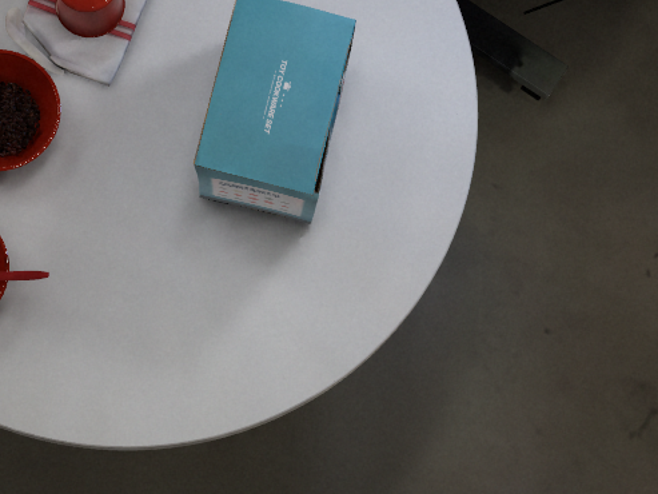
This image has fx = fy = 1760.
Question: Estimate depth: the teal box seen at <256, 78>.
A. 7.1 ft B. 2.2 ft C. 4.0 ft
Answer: A.

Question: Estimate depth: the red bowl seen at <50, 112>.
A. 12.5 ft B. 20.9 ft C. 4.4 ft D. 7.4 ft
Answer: D.

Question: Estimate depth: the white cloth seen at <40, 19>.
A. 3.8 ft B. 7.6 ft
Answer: B.

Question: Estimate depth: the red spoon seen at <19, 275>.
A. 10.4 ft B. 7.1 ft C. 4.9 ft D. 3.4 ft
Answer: B.

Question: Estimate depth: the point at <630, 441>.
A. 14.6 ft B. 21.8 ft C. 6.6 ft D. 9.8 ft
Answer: D.

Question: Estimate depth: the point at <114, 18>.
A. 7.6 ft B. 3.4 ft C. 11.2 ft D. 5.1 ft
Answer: A.

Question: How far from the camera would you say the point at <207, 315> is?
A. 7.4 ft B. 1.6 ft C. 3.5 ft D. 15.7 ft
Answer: A.

